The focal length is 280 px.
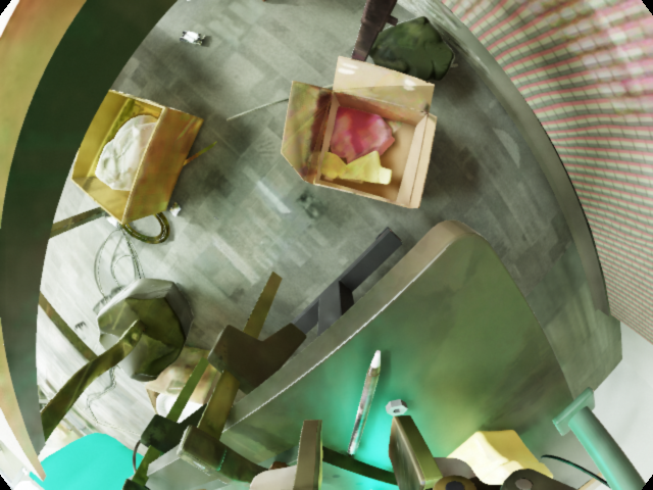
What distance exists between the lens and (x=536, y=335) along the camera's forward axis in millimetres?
130

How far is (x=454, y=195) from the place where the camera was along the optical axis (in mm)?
860

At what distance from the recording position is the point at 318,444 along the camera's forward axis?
73 mm

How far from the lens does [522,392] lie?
145 millimetres

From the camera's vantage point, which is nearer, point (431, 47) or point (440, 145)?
point (431, 47)

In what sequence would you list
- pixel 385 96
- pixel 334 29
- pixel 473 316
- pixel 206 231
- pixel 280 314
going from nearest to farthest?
pixel 473 316
pixel 385 96
pixel 334 29
pixel 206 231
pixel 280 314

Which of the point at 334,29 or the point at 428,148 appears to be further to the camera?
the point at 334,29

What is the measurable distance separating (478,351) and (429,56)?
0.822 meters

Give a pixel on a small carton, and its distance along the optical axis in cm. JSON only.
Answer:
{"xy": [388, 107], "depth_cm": 67.7}

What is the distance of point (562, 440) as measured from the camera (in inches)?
7.22

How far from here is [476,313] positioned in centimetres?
12.4

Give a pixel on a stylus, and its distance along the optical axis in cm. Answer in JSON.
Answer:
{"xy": [366, 397], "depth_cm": 13.1}

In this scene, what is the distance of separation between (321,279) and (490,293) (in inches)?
33.12

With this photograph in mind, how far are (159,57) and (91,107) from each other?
1010 millimetres

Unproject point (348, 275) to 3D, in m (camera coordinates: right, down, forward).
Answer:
(0.066, 0.091, 0.824)

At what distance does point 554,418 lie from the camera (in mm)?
162

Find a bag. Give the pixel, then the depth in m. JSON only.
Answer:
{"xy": [143, 303], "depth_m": 0.726}

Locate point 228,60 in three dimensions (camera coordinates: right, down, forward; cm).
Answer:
(-32.7, -61.3, 73.2)

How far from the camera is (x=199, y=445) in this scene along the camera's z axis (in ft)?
0.401

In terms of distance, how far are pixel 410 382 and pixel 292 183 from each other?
0.785 meters
